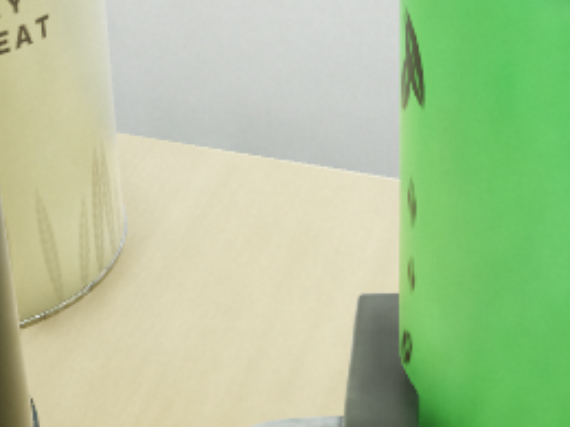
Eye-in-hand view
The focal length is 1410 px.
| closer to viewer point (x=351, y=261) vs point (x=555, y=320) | point (x=555, y=320) |
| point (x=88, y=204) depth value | 14 inches |
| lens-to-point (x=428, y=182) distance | 5 inches |
